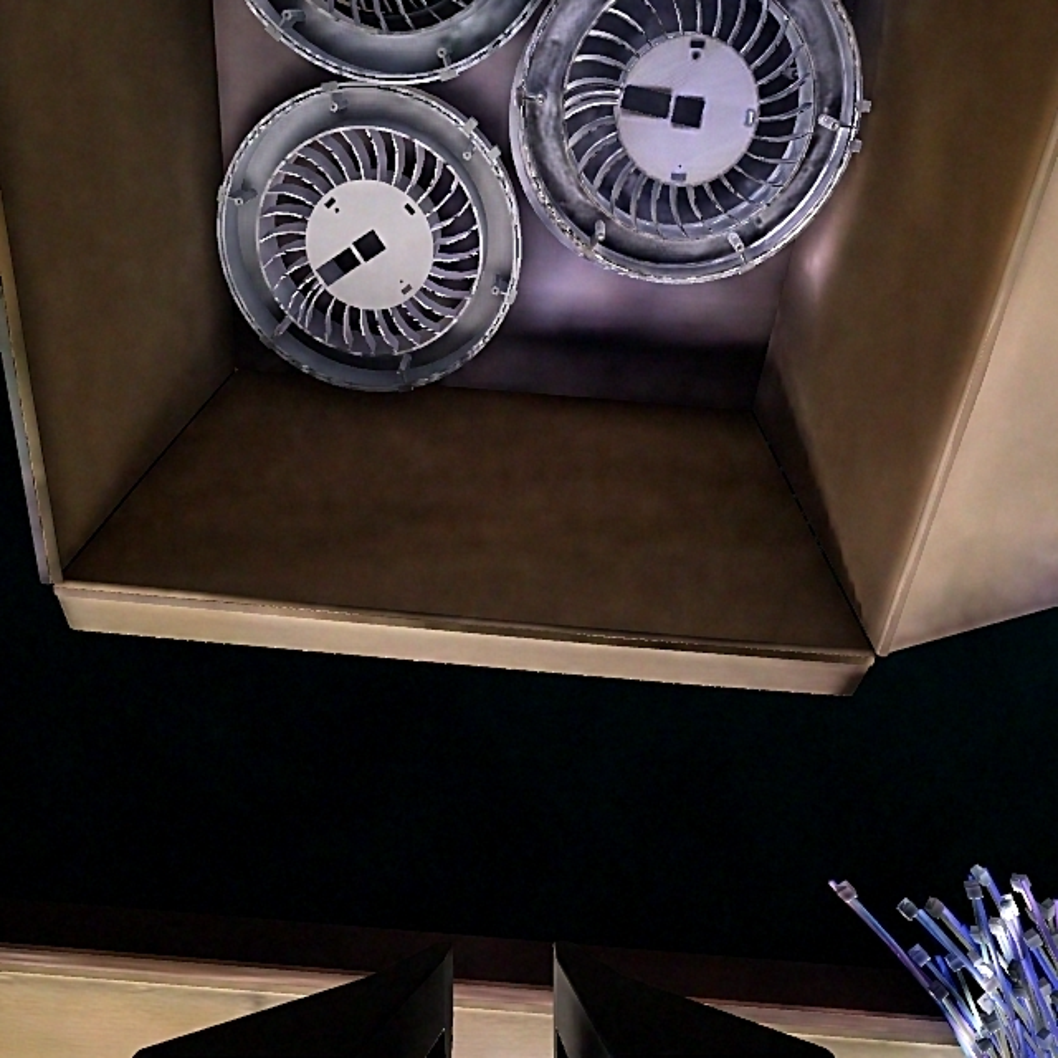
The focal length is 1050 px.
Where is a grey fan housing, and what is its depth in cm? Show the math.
Location: (822, 63)
Opposite edges: (521, 142), (861, 142)
Span in pixels = 861 − 521 = 340 px
Physical span ≈ 16.5 cm
Distance from the camera = focal length × physical span / span in pixels = 1050 × 16.5 / 340 = 51.0 cm
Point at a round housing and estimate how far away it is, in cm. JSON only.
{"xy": [463, 47], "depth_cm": 49.5}
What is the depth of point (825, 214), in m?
0.540
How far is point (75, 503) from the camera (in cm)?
41.0
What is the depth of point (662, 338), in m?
0.615
